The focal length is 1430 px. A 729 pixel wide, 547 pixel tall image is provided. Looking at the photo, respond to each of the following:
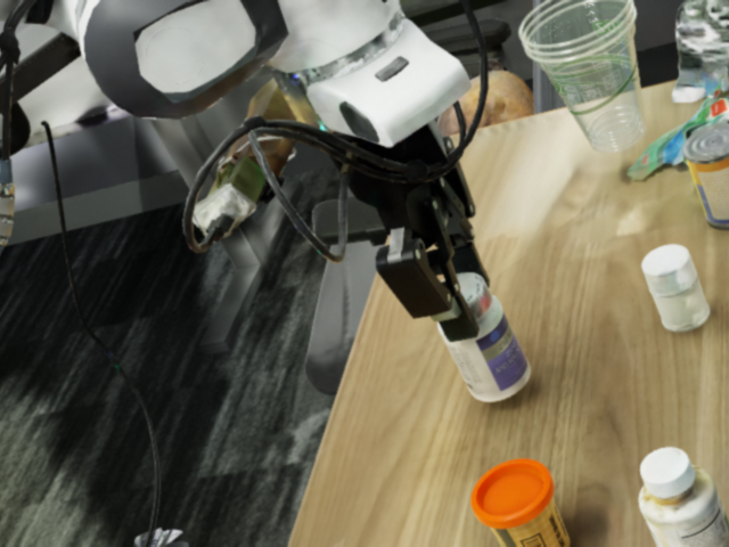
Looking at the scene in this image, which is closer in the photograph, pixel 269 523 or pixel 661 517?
pixel 661 517

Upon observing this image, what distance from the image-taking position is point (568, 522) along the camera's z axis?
88.8 cm

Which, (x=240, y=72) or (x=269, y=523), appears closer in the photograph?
(x=240, y=72)

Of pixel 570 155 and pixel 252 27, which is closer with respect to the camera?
pixel 252 27

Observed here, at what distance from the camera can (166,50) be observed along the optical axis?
77.8 centimetres

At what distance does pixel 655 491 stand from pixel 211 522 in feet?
6.93

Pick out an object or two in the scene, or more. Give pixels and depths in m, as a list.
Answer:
- white bottle (496, 368): 0.968 m
- clear plastic cup (611, 91): 1.156 m

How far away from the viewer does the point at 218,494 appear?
9.345 feet

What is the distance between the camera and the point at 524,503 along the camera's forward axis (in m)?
0.84

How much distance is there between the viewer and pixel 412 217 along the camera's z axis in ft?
2.90

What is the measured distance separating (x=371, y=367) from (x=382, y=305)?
0.08 metres

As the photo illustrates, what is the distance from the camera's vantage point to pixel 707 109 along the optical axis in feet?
3.62

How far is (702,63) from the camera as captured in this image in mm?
1195

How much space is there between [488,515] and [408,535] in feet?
0.37

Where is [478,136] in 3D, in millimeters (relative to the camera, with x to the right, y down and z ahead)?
(106, -127, 1319)

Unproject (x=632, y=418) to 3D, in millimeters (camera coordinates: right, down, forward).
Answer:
(177, 96, 938)

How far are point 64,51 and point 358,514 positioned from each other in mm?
423

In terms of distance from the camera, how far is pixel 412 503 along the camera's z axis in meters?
0.96
